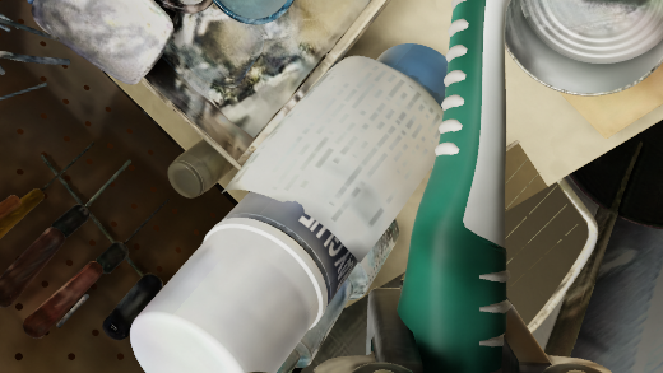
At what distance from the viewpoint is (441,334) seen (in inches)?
5.44

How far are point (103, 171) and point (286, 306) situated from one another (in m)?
0.347

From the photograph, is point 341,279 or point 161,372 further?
point 341,279

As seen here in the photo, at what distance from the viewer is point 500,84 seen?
14.1 cm

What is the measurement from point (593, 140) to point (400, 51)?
129 mm

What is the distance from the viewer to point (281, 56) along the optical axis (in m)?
0.521

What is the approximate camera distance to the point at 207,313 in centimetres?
30.9

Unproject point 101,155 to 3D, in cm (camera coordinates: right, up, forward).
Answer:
(-19.0, 2.5, 63.2)

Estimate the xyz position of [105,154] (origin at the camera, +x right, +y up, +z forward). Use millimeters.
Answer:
(-187, 26, 635)

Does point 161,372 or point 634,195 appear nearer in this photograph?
point 161,372

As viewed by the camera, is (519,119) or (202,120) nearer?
(519,119)

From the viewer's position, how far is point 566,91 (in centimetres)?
39.4

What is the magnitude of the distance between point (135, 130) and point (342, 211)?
350mm

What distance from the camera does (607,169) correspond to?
3.487 feet

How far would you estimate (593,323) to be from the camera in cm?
104.6

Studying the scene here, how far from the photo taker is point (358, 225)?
0.369 m

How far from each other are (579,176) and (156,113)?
0.611 metres

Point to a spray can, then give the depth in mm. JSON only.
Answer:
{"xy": [325, 197], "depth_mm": 367}
